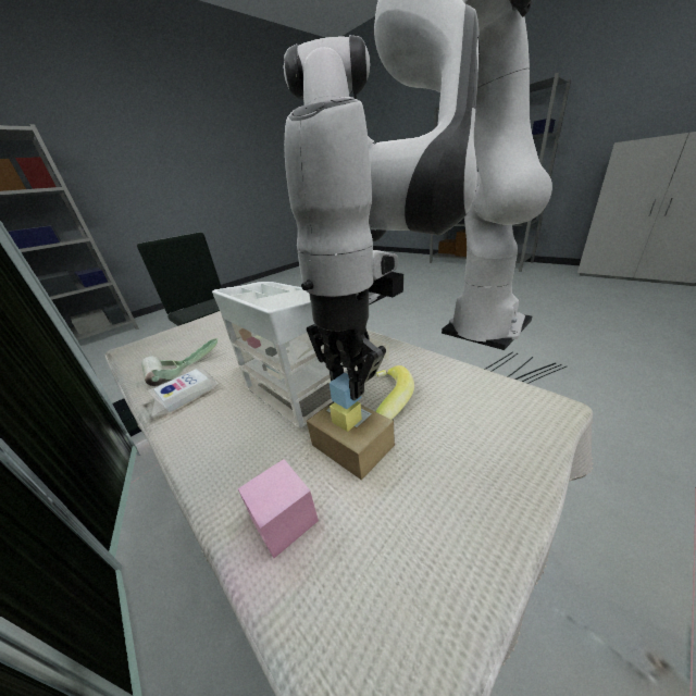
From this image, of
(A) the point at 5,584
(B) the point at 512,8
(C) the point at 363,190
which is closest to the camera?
(C) the point at 363,190

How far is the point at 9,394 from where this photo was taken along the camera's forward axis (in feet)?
2.724

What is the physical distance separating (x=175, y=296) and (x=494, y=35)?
6.859 feet

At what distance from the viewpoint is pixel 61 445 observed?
971mm

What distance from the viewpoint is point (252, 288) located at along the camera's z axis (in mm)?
623

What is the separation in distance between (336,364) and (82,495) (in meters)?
1.154

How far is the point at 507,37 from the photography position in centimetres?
47.4

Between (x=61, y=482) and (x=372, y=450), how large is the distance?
1093mm

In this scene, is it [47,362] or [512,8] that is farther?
[47,362]

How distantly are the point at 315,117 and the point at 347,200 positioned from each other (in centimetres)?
6.9

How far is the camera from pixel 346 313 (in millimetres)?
342

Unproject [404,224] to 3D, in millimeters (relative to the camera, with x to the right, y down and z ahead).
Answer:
(66, -146, 340)

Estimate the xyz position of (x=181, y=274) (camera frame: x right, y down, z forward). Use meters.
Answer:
(-1.145, -0.503, 1.977)

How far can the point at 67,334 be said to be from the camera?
120.6 centimetres

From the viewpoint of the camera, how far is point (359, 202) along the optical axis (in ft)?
0.933

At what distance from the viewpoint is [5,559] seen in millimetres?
576

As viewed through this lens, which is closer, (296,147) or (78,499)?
(296,147)
